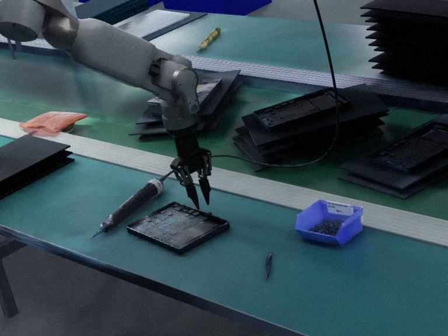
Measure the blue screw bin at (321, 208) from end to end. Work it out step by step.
Actual size ≈ 13.4 cm
Opposite edges: (296, 216), (362, 228)
Size in pixels = √((362 - 296)² + (228 - 216)²) = 67 px
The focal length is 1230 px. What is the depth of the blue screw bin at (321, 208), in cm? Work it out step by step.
Depth = focal length · actual size / size in pixels = 1230 · 13.4 / 67 = 246.0 cm
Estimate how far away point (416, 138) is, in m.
2.79
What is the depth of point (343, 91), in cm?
308.6
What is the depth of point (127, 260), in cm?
260.6
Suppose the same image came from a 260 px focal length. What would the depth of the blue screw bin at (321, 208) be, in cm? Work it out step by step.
Depth = focal length · actual size / size in pixels = 260 · 13.4 / 67 = 52.0 cm
